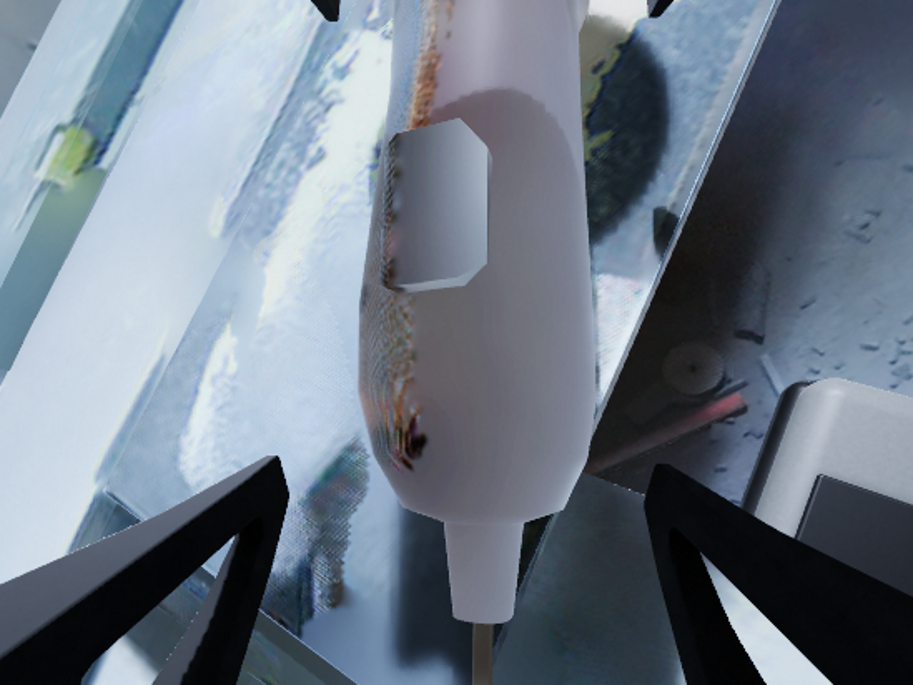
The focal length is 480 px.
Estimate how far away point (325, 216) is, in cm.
21.7
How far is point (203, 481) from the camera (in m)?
0.21
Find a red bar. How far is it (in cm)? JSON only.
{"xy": [637, 449], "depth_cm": 84.7}
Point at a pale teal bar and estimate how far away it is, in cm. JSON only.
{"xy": [88, 83], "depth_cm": 26.9}
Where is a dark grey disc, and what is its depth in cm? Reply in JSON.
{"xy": [699, 384], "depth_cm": 84.0}
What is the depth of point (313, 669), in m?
0.19
